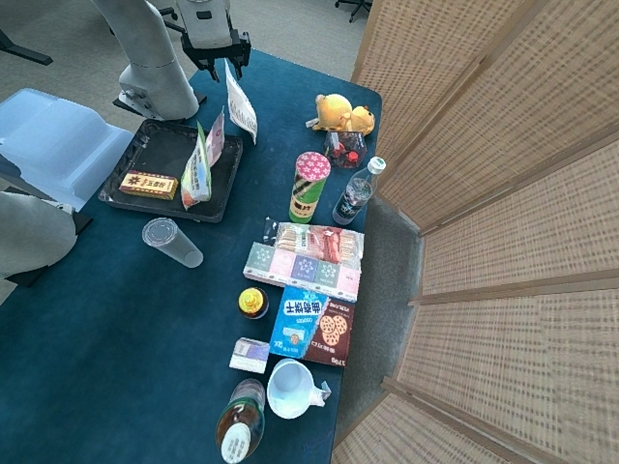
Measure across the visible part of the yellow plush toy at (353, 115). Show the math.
Physical span: about 19.0 cm
Edge pixels: (317, 112), (374, 117)
Span in pixels = sqrt((374 - 317)^2 + (117 - 112)^2) = 57 px
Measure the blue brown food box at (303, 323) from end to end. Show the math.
Physical span: about 16.1 cm
Edge pixels: (276, 318), (351, 333)
Span in pixels = sqrt((351 - 276)^2 + (333 - 318)^2) = 76 px
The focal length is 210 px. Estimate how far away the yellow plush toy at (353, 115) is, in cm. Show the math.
Depth = focal length * physical span / span in pixels = 210 * 19.0 / 57 = 70.0 cm
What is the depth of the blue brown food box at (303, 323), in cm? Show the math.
Depth = focal length * physical span / span in pixels = 210 * 16.1 / 76 = 44.5 cm
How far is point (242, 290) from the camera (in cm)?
48.8
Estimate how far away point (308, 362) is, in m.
0.45
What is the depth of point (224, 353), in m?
0.43
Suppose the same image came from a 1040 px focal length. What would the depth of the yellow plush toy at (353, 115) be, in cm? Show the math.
Depth = focal length * physical span / span in pixels = 1040 * 19.0 / 57 = 346.7 cm
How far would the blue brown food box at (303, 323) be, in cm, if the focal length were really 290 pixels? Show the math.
Depth = focal length * physical span / span in pixels = 290 * 16.1 / 76 = 61.4 cm
